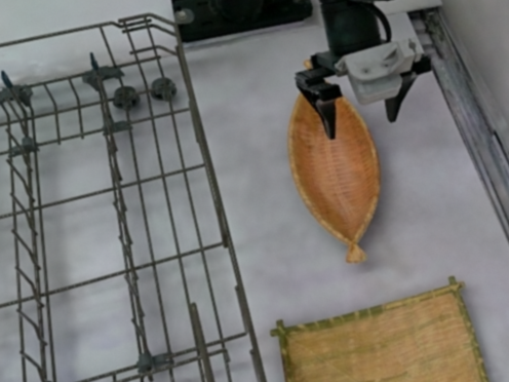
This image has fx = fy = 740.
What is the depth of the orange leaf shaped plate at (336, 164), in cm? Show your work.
Real span ~ 10.5 cm
Opposite edges: (293, 178), (380, 178)
Apparent span = 380 - 293 = 87 px
Distance = focal length * real span / apparent span = 740 * 10.5 / 87 = 89.3 cm
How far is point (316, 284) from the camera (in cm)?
86.1
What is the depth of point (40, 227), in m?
0.86
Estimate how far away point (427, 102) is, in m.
1.02
